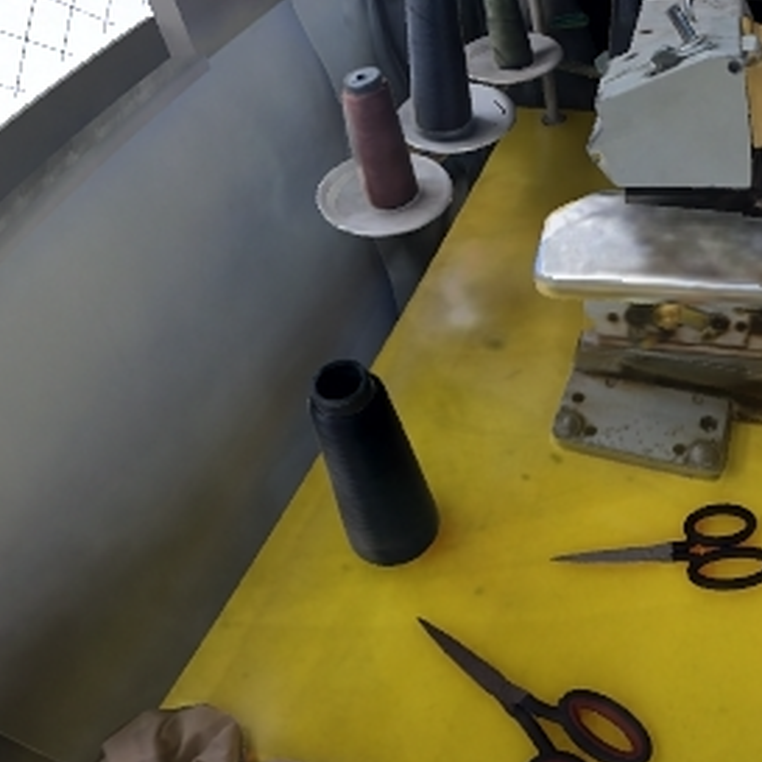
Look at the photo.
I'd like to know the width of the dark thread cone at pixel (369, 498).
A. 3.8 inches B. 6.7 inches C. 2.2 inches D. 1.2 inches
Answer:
C. 2.2 inches
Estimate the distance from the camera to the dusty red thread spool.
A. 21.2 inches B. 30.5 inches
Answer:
A. 21.2 inches
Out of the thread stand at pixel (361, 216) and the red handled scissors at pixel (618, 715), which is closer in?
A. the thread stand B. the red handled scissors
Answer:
B. the red handled scissors
